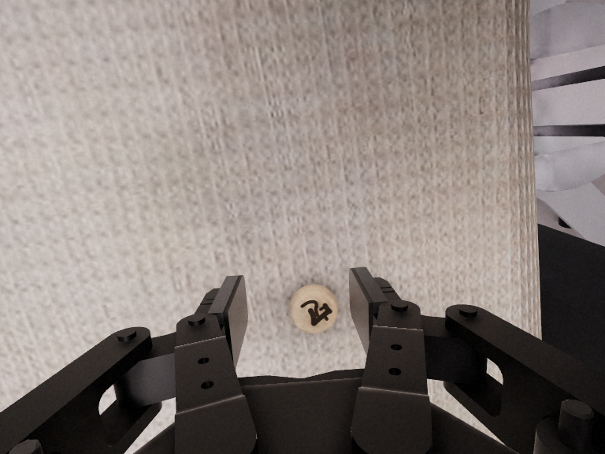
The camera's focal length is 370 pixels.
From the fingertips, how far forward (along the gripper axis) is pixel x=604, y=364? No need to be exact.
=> 13 cm
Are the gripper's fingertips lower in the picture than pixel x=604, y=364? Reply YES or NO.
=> NO
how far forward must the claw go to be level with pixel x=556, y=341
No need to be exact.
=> 19 cm
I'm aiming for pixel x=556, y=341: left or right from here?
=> right
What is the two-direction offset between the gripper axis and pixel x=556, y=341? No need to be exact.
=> 27 cm right; 14 cm down
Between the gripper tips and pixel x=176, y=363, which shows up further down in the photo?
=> pixel x=176, y=363
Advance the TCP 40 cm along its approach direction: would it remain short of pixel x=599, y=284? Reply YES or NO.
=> NO
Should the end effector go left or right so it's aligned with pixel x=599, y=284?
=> right
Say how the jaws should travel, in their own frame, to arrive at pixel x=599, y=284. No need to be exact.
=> 32 cm right; 8 cm down; 21 cm forward
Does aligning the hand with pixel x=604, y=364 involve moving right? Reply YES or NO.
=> YES
